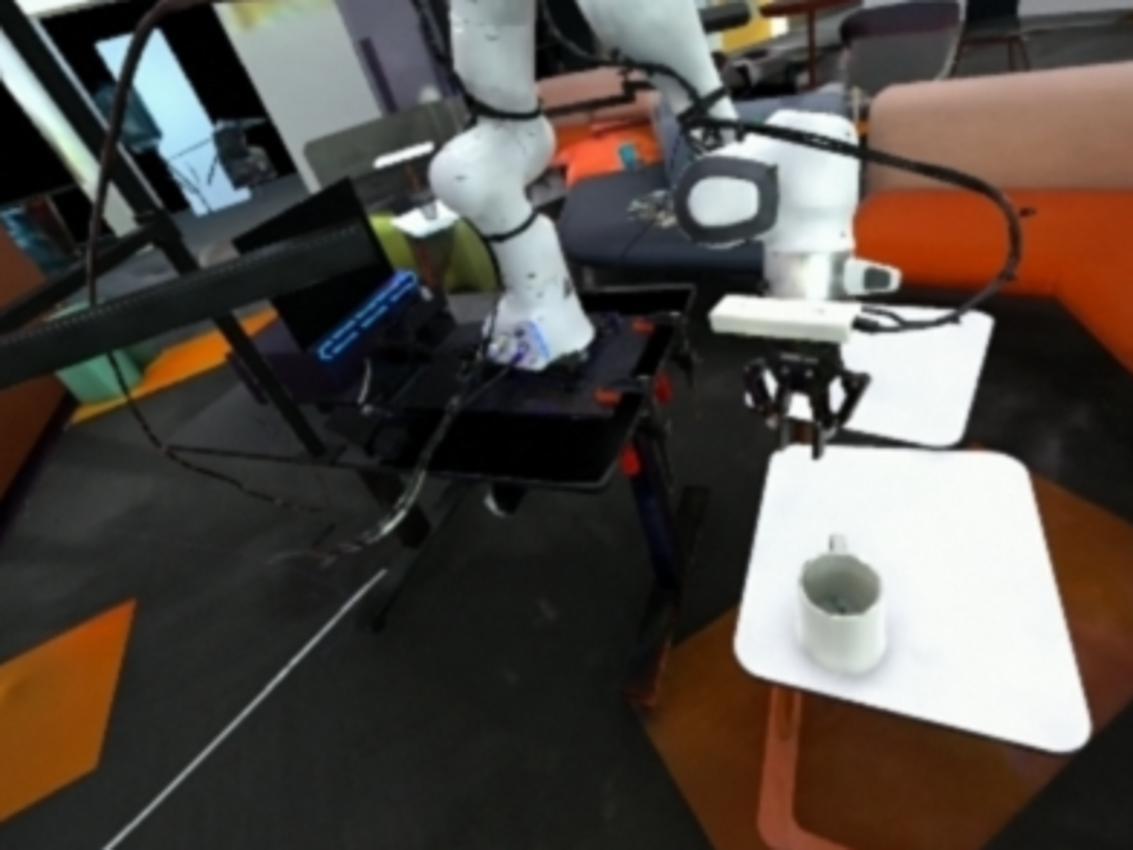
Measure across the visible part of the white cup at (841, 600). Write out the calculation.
Actual span ≈ 15.1 cm
Endpoints: (841, 534), (841, 672)
Apparent span = 672 - 534 = 138 px
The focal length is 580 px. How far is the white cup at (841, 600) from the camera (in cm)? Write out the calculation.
Distance from the camera = focal length * actual span / apparent span = 580 * 15.1 / 138 = 63.5 cm
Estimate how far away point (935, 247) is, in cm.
174.2
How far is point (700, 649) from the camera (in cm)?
138.3
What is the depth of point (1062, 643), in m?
0.64
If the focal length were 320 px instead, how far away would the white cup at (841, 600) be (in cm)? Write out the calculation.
Distance from the camera = focal length * actual span / apparent span = 320 * 15.1 / 138 = 35.0 cm
